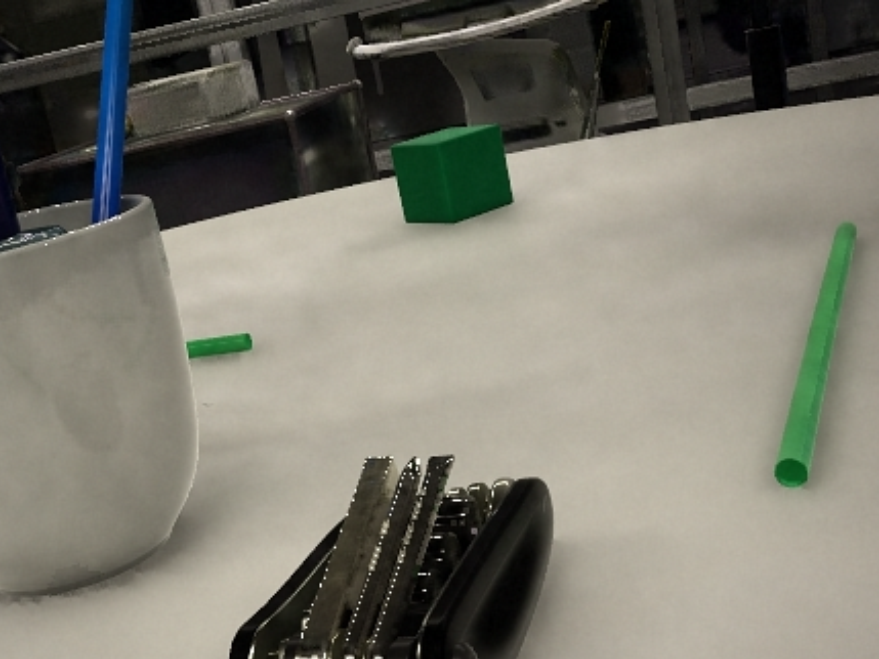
Prompt: Which lies at a shorter distance from the camera: the white mug @ column 95, row 404 or the green cube @ column 476, row 166?
Response: The white mug.

Prompt: how wide would u say the green cube @ column 476, row 166 is
Response: 6.7 centimetres.

Prompt: How far is the blue straw @ column 117, row 103 away from the green cube @ column 476, row 166?
Response: 41.6 centimetres.

